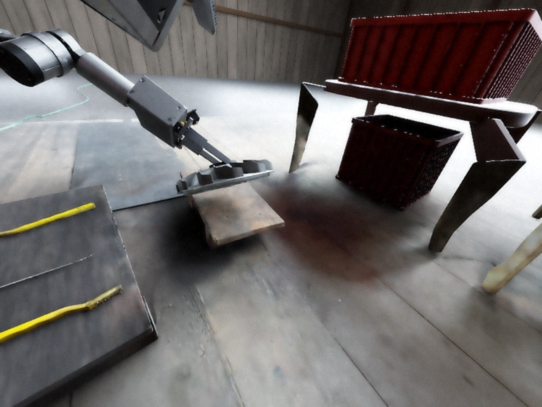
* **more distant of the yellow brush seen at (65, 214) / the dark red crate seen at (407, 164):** the dark red crate
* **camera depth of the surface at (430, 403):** 321 millimetres
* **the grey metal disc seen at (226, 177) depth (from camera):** 383 millimetres
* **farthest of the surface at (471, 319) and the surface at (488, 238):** the surface at (488, 238)
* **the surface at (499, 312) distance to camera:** 461 millimetres
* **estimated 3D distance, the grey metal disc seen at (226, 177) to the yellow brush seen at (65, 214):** 354 millimetres
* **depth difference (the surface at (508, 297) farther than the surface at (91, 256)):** 122 millimetres
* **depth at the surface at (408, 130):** 907 millimetres
